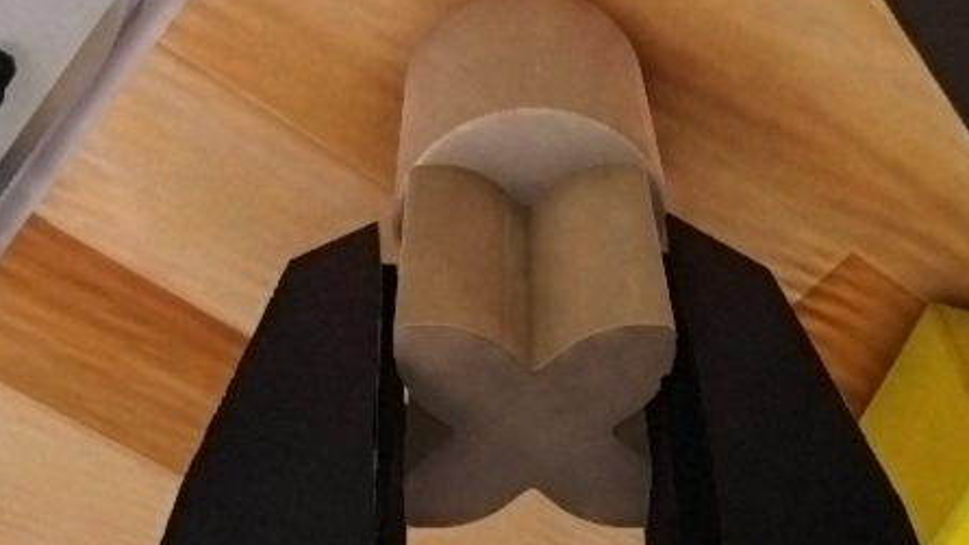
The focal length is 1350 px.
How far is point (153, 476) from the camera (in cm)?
19.8
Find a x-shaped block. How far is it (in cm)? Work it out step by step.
Location: (550, 292)
Edge pixels: (393, 345), (675, 345)
Size in the image = 675 - 393 = 282 px
Physical size: about 2.4 cm
Distance from the camera = focal length * physical size / size in the image = 1350 * 2.4 / 282 = 11.5 cm
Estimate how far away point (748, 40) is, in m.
0.161
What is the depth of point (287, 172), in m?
0.171
